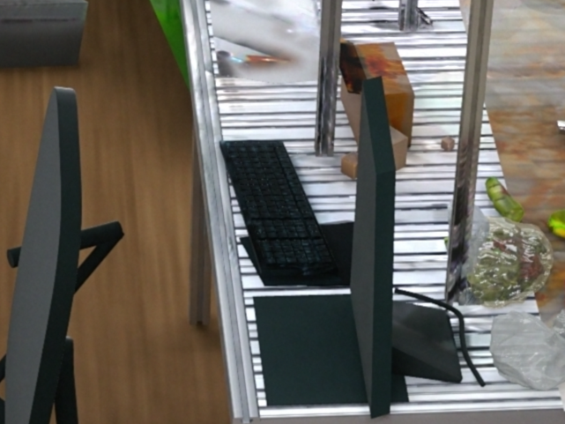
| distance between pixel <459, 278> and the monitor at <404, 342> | 0.19 m |
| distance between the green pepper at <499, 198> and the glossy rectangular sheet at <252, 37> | 0.63 m |
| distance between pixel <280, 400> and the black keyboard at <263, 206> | 0.46 m |
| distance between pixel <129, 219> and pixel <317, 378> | 1.62 m |
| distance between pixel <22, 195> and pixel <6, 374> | 1.41 m |
